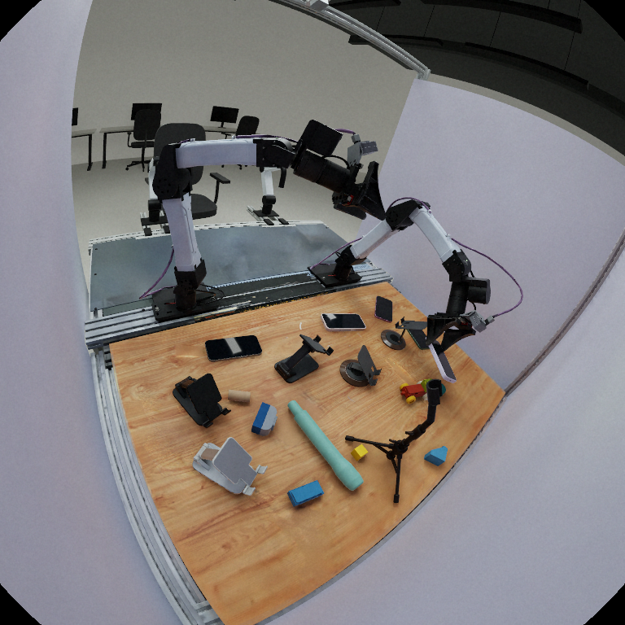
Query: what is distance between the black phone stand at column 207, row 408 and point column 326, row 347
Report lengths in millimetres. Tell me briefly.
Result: I'd say 407 mm.
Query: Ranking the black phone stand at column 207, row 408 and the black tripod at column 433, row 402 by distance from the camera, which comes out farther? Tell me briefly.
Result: The black phone stand, by depth.
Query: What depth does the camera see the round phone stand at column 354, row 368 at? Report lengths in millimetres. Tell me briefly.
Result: It's roughly 765 mm from the lens.
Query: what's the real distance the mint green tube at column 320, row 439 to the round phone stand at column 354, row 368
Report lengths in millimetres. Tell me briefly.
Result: That's roughly 253 mm.
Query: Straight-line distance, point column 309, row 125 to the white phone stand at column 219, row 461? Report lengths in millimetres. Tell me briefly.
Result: The distance is about 623 mm.
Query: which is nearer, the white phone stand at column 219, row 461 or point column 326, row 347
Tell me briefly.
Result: The white phone stand at column 219, row 461 is nearer.
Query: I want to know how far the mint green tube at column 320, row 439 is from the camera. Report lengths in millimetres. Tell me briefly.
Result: Depth: 562 mm.
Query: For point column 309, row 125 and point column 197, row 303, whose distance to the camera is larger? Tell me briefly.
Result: Point column 197, row 303 is further.
